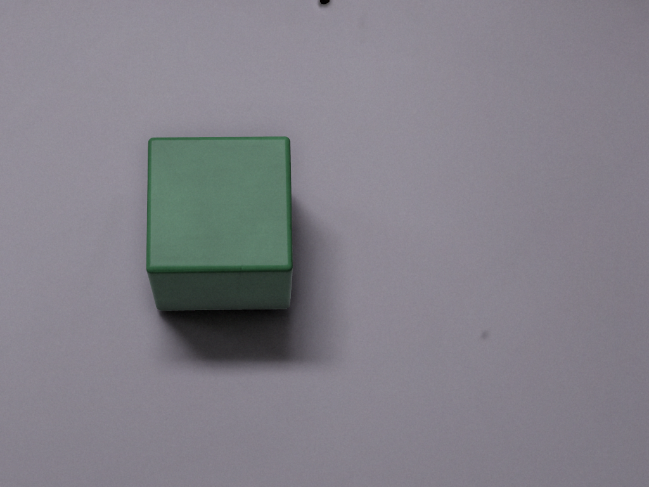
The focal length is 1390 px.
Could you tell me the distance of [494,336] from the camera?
41.7 cm

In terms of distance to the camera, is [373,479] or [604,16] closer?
[373,479]

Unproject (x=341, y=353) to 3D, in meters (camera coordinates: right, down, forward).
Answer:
(0.005, 0.033, 0.413)

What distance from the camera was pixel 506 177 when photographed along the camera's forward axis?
17.05 inches

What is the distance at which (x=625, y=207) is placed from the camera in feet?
1.417

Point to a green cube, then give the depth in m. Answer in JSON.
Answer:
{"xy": [216, 196], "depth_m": 0.383}

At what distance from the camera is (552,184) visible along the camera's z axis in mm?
433

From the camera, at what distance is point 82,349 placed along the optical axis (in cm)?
41.0

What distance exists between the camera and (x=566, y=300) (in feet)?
1.382

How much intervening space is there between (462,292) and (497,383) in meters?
0.030

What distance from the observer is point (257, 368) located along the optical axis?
41.0 cm

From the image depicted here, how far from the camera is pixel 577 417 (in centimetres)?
41.0

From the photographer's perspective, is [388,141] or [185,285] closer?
[185,285]

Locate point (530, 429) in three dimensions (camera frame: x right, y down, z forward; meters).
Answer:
(0.061, 0.055, 0.408)

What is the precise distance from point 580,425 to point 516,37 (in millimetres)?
127

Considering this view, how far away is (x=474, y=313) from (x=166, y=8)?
139 mm

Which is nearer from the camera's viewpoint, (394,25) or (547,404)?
(547,404)

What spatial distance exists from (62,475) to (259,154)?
108 millimetres
